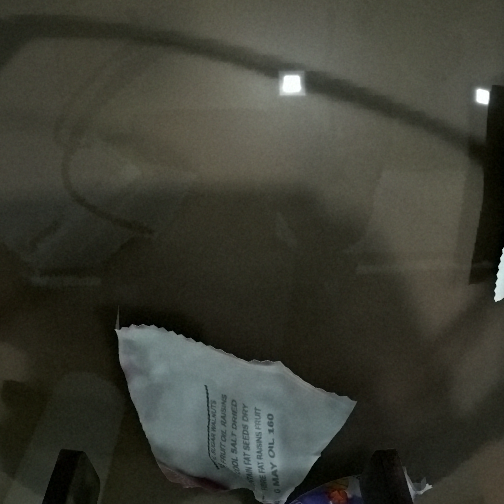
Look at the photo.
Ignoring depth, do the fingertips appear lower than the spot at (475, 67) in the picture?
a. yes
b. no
a.
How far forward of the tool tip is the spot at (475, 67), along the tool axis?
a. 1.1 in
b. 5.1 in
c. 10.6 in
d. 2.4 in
a.
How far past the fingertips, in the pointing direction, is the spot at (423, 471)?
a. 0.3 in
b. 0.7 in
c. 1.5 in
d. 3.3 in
b.
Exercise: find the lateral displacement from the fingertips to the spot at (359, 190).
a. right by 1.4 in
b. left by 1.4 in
a.
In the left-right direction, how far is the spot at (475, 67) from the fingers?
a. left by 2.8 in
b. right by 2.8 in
b.
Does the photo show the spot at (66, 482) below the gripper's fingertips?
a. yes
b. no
a.
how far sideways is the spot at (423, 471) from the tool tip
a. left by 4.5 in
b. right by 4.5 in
b.
